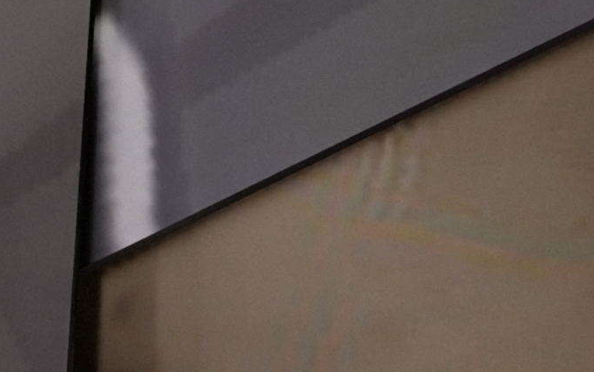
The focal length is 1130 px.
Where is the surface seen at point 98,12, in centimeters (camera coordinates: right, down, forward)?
(-3.6, -3.2, 20.5)

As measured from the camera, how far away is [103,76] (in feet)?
0.65

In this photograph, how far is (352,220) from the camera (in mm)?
180

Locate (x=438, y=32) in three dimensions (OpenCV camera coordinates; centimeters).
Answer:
(2.2, -2.4, 18.4)

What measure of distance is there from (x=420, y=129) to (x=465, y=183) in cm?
1.2

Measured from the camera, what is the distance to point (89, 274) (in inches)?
7.46

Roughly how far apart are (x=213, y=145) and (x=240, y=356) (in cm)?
3.6

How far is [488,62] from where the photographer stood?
0.589 ft

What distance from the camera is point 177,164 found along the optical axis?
0.19 metres

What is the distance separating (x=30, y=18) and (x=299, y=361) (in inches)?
3.22

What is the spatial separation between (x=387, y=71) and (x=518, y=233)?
1.33 inches

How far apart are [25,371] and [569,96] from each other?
0.10m

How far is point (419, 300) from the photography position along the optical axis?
17.2 cm

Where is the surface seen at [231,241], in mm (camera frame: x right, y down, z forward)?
(-11, 9, 184)

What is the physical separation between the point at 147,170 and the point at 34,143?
0.02m

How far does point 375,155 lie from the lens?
18.3 cm

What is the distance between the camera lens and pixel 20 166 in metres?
0.19

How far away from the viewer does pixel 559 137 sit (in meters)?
0.18
